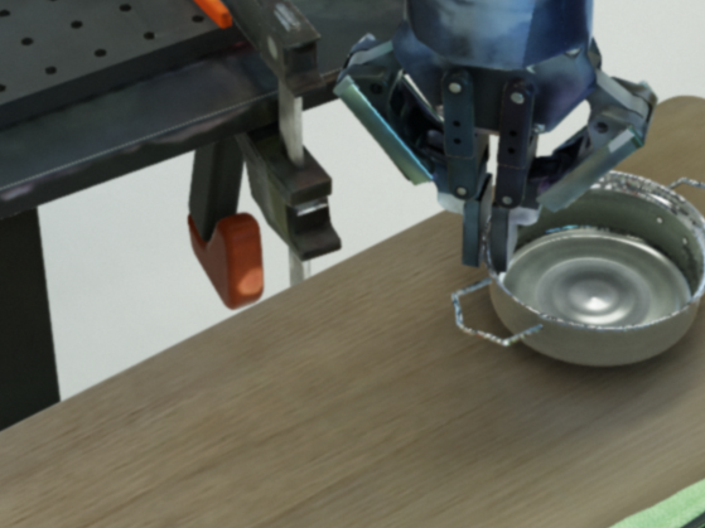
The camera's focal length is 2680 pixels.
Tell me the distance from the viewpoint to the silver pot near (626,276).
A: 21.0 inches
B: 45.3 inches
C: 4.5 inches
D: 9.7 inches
B
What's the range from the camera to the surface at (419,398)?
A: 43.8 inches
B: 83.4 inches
A
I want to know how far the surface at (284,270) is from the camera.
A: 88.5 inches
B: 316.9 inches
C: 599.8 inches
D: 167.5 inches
A
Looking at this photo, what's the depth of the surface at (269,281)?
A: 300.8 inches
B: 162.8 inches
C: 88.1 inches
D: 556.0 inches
C
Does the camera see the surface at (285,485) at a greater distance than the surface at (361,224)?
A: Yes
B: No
B
